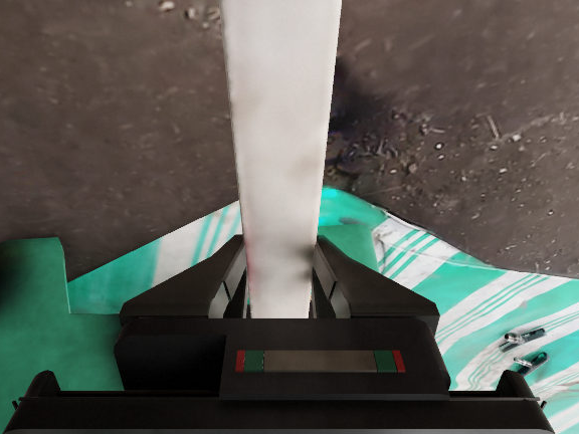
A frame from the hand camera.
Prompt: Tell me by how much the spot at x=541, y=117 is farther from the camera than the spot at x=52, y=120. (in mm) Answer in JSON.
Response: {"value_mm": 65}

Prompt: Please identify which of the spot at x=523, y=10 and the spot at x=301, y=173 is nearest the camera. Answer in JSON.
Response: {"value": "spot at x=301, y=173"}

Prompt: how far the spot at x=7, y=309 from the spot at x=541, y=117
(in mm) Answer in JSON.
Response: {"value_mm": 420}

